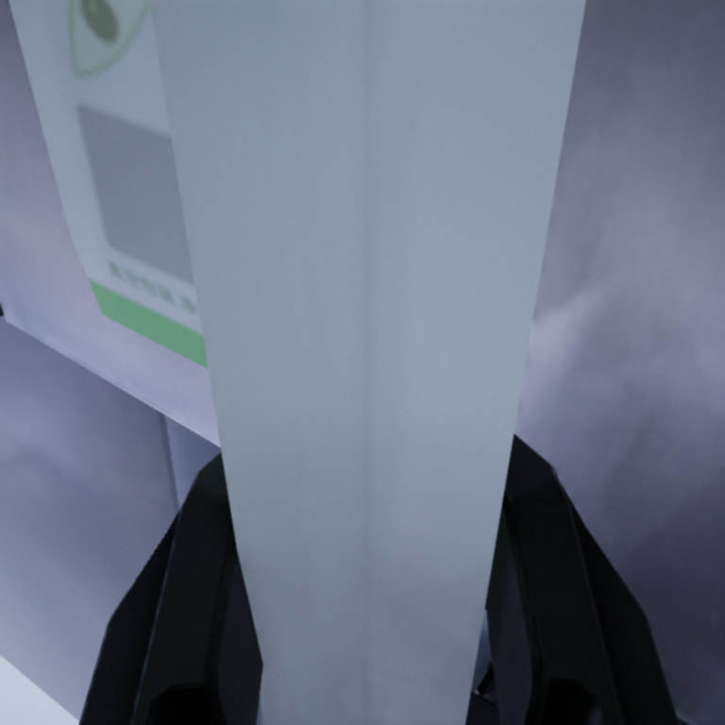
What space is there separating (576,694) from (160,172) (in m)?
0.228

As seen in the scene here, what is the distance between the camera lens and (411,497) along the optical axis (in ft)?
0.325

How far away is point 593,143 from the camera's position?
0.210 m

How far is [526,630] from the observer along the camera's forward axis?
8.7 cm

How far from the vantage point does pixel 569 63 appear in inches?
2.38

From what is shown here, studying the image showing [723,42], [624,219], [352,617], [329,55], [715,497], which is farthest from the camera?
[715,497]

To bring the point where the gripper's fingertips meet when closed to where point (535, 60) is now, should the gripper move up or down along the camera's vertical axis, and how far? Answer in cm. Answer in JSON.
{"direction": "up", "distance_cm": 3.5}

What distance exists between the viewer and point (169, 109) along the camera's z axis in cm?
6.3

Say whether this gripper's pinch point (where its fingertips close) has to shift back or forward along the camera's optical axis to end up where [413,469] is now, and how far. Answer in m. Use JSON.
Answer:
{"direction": "back", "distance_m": 0.036}

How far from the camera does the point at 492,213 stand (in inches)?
2.81

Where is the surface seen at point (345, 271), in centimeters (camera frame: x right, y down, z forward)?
(-0.2, -0.9, 7.9)

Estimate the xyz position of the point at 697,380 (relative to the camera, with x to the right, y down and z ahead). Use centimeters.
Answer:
(9.9, 0.5, 23.2)

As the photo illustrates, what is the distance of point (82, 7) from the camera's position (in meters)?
0.243

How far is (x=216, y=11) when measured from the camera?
60mm

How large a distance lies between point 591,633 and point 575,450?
0.195m

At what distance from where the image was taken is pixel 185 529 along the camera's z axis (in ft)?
0.326

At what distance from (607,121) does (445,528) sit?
145 mm

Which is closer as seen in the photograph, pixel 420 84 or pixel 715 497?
pixel 420 84

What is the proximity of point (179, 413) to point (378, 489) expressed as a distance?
342 millimetres

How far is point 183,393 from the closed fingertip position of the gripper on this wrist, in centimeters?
29.6

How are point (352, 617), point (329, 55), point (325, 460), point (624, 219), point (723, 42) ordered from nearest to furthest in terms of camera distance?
point (329, 55)
point (325, 460)
point (352, 617)
point (723, 42)
point (624, 219)

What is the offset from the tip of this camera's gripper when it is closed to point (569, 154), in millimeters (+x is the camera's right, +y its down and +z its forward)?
(56, -68, 84)

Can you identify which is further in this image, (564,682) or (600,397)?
(600,397)

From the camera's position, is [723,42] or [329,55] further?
[723,42]

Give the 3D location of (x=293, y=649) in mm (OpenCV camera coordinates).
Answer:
(-10, 43, 117)

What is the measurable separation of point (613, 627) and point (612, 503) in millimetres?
195

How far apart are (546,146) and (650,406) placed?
0.199 m
